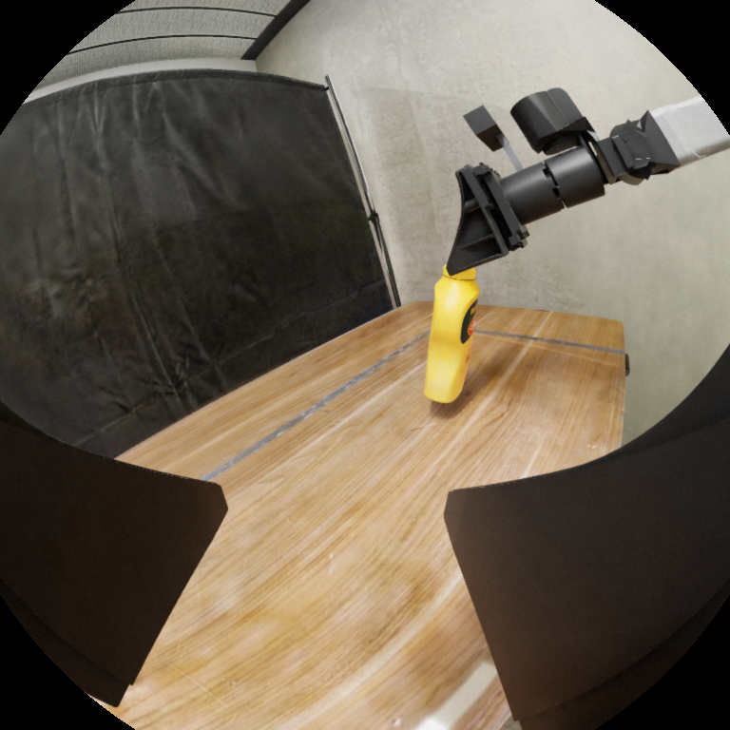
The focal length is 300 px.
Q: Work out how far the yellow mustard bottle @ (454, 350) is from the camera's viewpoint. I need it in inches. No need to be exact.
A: 14 in.
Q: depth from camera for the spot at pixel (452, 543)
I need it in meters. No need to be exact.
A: Depth: 0.07 m.
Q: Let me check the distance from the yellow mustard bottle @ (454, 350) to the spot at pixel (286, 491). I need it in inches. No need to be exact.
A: Roughly 11 in.
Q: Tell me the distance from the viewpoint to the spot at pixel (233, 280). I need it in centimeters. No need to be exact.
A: The camera is 64 cm from the spot at pixel (233, 280).
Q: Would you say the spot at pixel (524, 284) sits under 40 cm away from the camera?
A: Nope
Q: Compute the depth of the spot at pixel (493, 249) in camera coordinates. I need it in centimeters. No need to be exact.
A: 28 cm, roughly.
